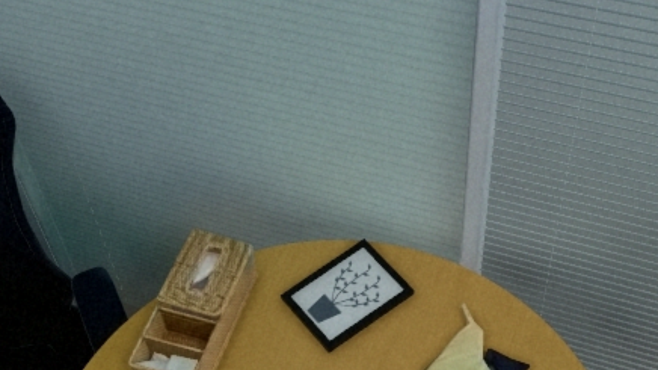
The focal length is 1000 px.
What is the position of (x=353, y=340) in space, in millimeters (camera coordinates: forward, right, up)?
(1877, 46, -290)

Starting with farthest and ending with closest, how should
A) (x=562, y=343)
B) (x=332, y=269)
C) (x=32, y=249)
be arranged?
(x=32, y=249) → (x=332, y=269) → (x=562, y=343)

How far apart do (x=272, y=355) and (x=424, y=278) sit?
1.094 ft

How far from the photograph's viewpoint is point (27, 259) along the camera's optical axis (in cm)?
229.8

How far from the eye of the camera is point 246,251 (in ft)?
6.258

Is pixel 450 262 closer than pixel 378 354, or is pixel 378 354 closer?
pixel 378 354

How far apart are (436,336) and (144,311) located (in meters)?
0.563

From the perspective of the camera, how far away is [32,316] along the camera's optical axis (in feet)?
7.592

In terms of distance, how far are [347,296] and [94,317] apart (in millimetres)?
516

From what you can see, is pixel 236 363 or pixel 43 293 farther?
pixel 43 293

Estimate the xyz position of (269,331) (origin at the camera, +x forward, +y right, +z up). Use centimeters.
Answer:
(190.0, -11.2, -27.6)

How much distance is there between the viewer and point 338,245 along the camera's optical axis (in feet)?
6.634

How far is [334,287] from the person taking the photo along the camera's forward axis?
1.944 m

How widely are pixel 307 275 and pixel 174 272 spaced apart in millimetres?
265

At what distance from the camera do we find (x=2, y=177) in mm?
2223

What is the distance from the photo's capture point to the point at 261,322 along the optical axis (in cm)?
191.4

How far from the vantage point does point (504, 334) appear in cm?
186.7

